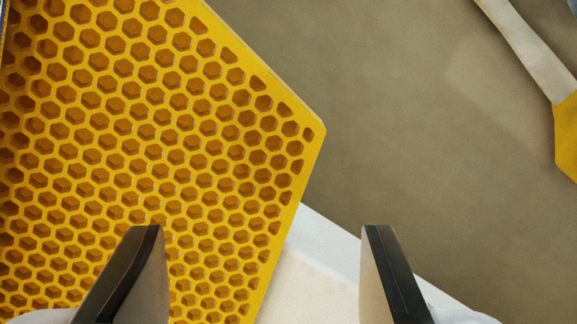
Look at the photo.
In terms of distance to the camera, between pixel (62, 84) and pixel (363, 16) the larger belongs to pixel (363, 16).
From where the picture was taken, pixel (257, 250) is about 7.0 in away.
The camera is separated from pixel (70, 237) by 6.7 in.
